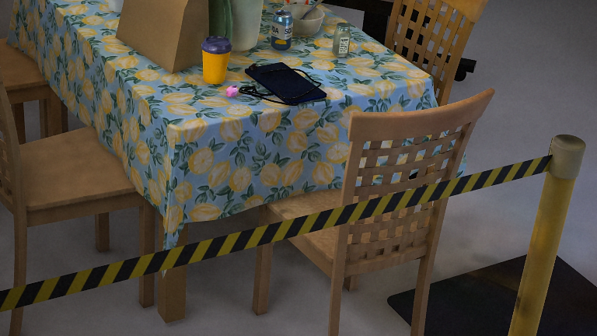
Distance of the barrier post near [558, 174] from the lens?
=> About 218 cm.
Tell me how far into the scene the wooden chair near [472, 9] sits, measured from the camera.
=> Its depth is about 327 cm.
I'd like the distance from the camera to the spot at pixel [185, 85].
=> The spot at pixel [185, 85] sits about 293 cm away.
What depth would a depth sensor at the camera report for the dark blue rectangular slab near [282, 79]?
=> Around 299 cm.
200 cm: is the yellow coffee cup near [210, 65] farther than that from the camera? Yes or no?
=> yes
